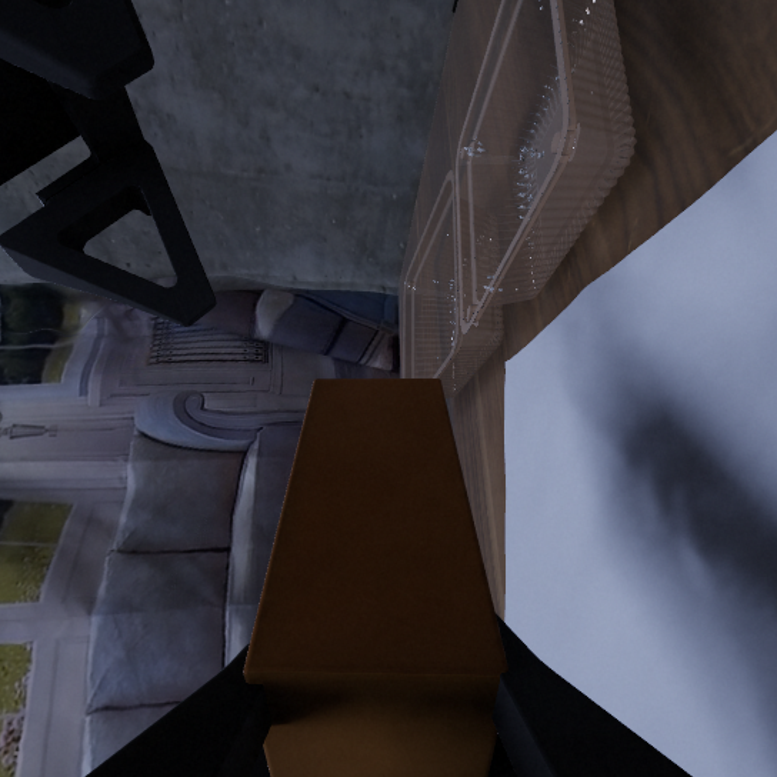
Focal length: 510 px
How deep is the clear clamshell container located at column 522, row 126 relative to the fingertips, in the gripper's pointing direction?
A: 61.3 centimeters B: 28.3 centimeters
B: 28.3 centimeters
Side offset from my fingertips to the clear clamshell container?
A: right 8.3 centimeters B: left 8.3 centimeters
A: right 8.3 centimeters
